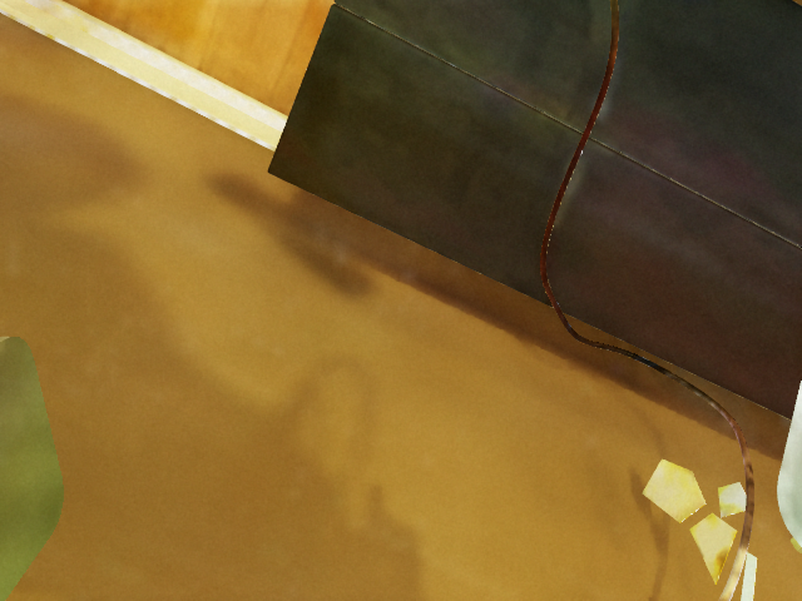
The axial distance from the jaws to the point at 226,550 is 25.4 centimetres.
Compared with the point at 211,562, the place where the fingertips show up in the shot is higher.
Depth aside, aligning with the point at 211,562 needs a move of 11.9 centimetres left and 25.5 centimetres down.
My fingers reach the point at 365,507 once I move 2.9 centimetres left, 28.7 centimetres down and 33.3 centimetres forward.
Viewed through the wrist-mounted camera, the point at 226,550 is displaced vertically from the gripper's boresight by 25.7 centimetres down.
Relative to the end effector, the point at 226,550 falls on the left.
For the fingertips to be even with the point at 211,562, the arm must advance 24.2 centimetres.
